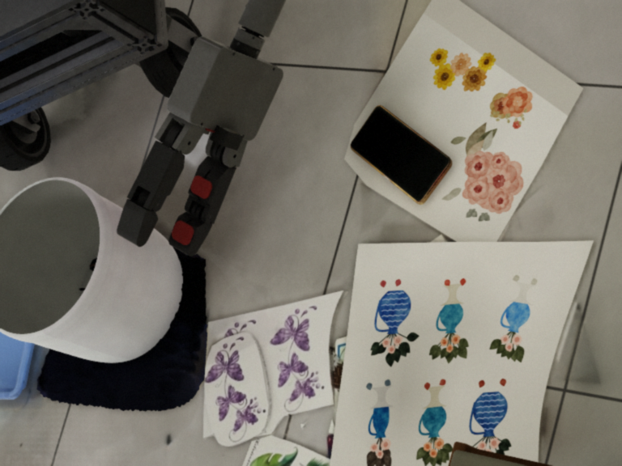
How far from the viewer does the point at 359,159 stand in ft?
8.752

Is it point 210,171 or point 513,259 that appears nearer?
point 513,259

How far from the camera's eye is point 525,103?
2.537 metres

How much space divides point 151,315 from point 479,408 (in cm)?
54.4

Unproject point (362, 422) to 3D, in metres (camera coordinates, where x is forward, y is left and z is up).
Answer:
(2.523, -0.070, -0.257)

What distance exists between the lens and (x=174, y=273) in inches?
108.34

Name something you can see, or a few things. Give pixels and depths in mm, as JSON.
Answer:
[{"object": "black phone", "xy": [395, 163], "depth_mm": 2617}, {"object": "butterfly decal sheet", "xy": [307, 360], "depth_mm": 2609}, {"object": "dark navy cloth", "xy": [61, 379], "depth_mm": 2859}, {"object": "patterned paper scraps", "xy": [340, 343], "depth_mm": 2587}]

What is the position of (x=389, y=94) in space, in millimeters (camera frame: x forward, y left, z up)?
(2674, -113, 199)

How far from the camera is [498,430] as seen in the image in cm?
240.3

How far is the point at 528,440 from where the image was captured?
2374 mm

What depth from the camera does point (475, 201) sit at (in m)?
2.533

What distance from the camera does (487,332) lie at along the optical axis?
245.8cm

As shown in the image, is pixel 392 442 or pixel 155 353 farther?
pixel 155 353

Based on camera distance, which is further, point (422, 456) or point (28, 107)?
point (28, 107)

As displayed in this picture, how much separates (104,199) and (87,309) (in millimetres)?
172

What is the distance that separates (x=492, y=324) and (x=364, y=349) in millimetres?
199

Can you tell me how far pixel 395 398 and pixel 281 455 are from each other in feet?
0.635

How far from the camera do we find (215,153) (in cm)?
266.0
